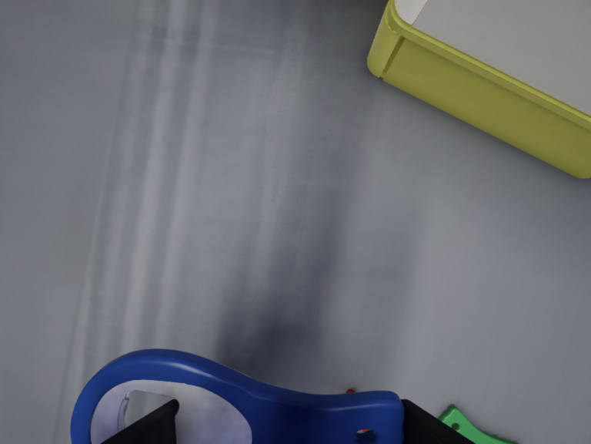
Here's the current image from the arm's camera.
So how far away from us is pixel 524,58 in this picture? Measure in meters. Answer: Roughly 0.153 m.
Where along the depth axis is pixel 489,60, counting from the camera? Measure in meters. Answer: That's 0.165 m.
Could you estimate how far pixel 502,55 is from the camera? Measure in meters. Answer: The camera is 0.158 m from pixel 502,55.
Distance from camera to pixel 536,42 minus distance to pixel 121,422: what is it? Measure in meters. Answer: Roughly 0.054 m farther from the camera.
